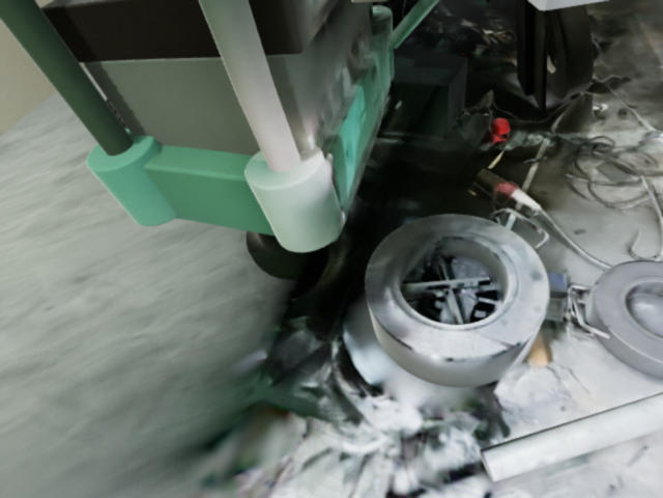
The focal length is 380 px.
**Question:** From this photo, how wide is the thick grey ring at 464,309? I need it in millimetres.
**Answer:** 387 mm

**Question:** distance camera the grey cable at 577,249
I need it in millimetres.
**Answer:** 1015 mm

**Question:** distance camera the thick grey ring at 464,309
I need it in millimetres.
**Answer:** 903 mm

